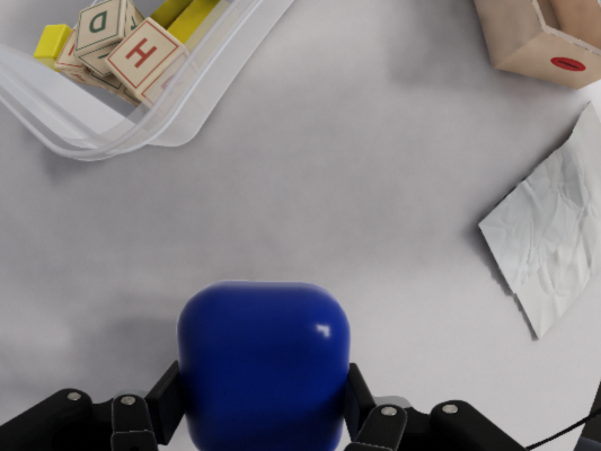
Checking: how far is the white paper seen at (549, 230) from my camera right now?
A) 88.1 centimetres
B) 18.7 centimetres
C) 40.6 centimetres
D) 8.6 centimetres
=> B)
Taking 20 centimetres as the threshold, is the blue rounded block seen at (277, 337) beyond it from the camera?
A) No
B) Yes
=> A)
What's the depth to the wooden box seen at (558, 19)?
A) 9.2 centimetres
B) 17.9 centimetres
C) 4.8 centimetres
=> B)
